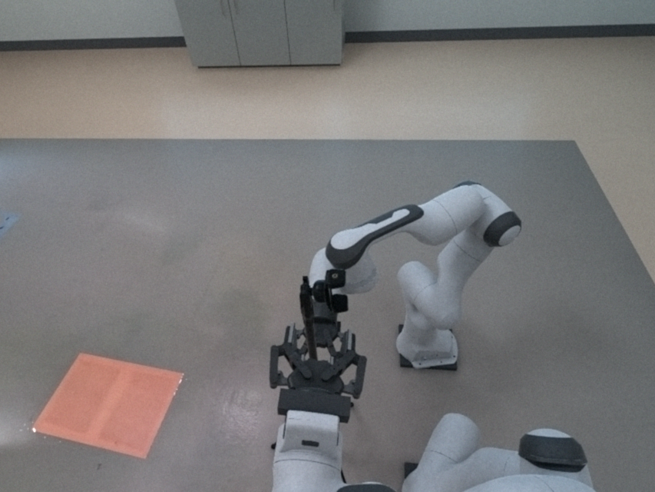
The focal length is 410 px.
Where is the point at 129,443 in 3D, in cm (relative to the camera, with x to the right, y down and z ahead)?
(-68.0, 67.8, 138.3)

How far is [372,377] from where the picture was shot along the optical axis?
1.522 metres

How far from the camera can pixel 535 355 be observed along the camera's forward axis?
156.2 centimetres

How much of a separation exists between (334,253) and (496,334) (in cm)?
97.6

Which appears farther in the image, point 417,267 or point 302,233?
point 302,233

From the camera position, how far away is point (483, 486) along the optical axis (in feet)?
1.966

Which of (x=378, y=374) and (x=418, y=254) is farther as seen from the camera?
(x=418, y=254)

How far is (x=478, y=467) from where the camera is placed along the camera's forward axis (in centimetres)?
87.4

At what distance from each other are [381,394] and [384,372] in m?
0.086

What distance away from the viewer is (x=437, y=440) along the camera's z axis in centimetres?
100.3

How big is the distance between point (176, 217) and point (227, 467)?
1.276 metres

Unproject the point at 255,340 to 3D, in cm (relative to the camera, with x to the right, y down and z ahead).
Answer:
(-29.1, 37.9, 163.5)

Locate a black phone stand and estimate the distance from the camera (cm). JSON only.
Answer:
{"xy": [337, 277], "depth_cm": 66.3}

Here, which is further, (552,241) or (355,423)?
(552,241)

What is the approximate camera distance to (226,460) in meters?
1.342

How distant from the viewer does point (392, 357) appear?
1.571 metres

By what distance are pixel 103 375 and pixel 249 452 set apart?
66.2 cm

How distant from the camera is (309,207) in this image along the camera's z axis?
2152mm
